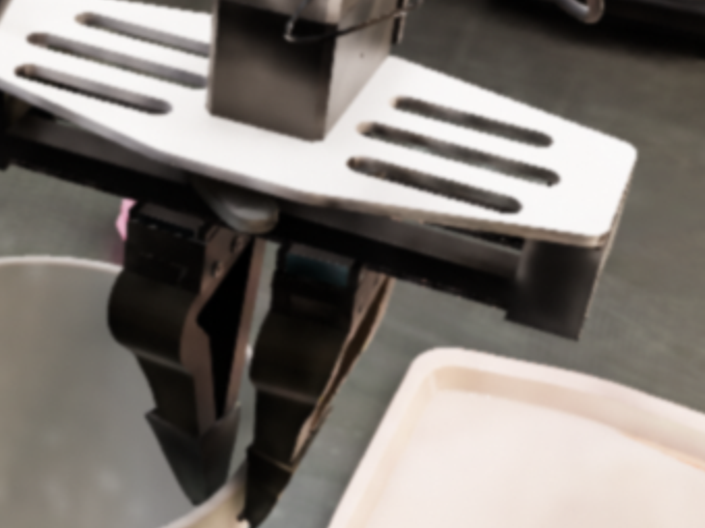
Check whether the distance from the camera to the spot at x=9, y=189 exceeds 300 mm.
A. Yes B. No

A. Yes

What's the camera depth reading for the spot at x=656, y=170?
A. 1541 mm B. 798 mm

B. 798 mm

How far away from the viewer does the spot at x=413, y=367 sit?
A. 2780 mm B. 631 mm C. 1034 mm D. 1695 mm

B. 631 mm

